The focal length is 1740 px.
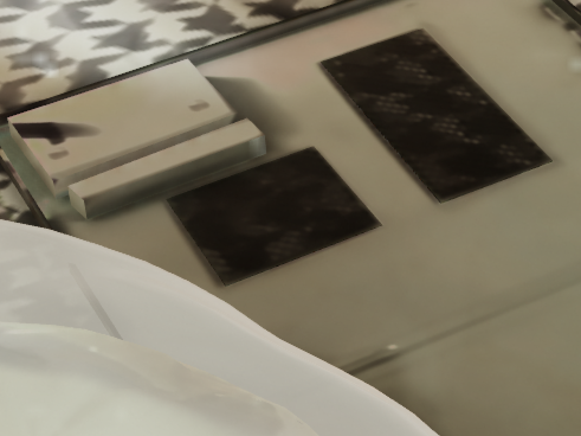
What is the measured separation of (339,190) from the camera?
886mm

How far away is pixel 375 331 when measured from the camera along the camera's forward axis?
2.657ft

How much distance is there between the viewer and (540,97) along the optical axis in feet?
3.071

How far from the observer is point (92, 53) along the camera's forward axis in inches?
38.80

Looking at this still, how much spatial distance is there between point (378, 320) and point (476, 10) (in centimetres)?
25.9

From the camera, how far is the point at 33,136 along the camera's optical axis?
0.911 meters

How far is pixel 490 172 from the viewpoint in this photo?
0.890 metres

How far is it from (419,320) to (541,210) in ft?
0.325

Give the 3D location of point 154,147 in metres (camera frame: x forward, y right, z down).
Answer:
(0.903, -0.070, -0.036)

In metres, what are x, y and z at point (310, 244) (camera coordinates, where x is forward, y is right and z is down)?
(0.856, 0.010, 0.013)

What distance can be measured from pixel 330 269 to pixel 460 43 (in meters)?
0.198

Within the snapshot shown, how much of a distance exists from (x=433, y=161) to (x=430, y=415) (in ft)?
0.572

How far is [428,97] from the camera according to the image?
0.940 metres

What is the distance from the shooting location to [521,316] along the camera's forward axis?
2.663 ft

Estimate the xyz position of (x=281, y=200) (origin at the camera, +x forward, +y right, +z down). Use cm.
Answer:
(88.2, -0.5, -0.9)

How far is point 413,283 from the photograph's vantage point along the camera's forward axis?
832mm

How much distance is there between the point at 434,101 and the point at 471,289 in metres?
0.147

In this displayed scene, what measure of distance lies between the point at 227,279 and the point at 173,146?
94 mm
